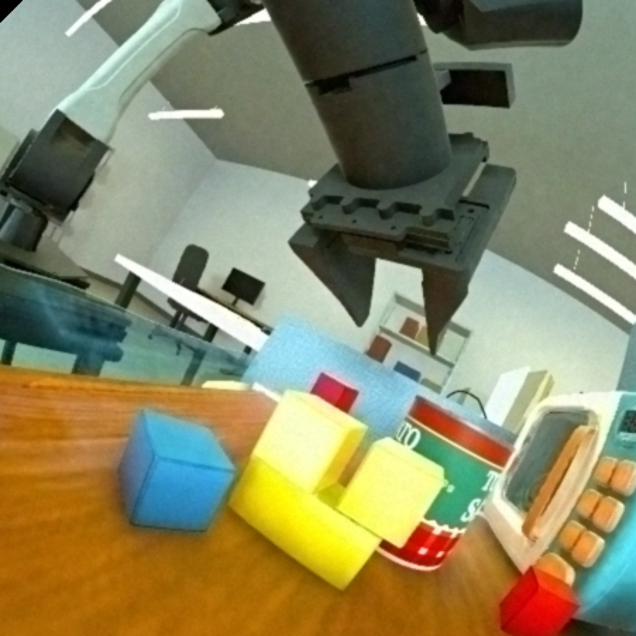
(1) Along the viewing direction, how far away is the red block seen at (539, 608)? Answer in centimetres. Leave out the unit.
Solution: 7.6
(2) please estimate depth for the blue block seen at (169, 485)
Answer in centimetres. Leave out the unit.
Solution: 7.9
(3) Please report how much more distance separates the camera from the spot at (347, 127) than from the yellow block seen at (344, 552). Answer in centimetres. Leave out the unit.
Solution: 2.3
